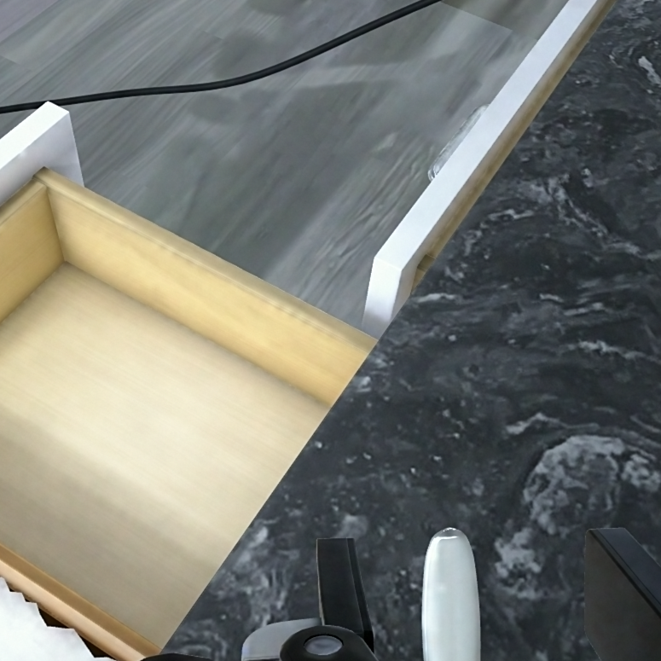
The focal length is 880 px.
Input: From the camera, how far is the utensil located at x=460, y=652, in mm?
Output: Approx. 216 mm
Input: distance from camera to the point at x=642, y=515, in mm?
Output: Approx. 381 mm
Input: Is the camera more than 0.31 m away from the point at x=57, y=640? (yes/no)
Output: Yes
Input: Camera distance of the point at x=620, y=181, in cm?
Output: Approx. 50.1 cm
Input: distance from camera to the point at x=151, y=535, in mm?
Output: Approx. 513 mm
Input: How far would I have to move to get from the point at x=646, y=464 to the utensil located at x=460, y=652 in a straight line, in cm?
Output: Approx. 21.1 cm
